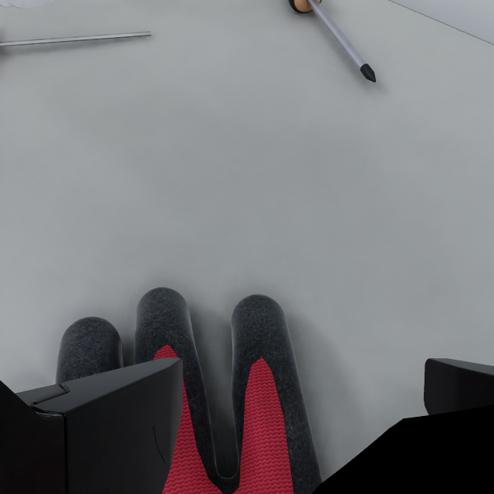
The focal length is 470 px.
How much does the wrist need to advance for the fingertips to be even with the point at (424, 265)? Reply in plain English.
Looks like 11.4cm.
How much does the wrist need to advance for the fingertips to be even with the point at (3, 62)? Reply in plain English.
Looks like 21.9cm.
How much does the wrist need to advance for the fingertips to be even with the point at (255, 453)? Reply in plain English.
Looks like 3.3cm.
Left or right of the claw is the point at (3, 62)? Reply in plain English.
Going by the photo, left.
Compute the x-y correction (end-effector frame, no approach) needed to point the gripper at the point at (255, 453). Reply in plain English.
0.9cm left and 3.0cm down, roughly.
Relative to my gripper, is the point at (424, 265) on the left or the right? Reply in plain English.
Looks like right.
Robot, how far up or down in your own frame do you need to shift to line up with the point at (424, 265)? Reply in plain English.
1.6cm up in the tool frame.
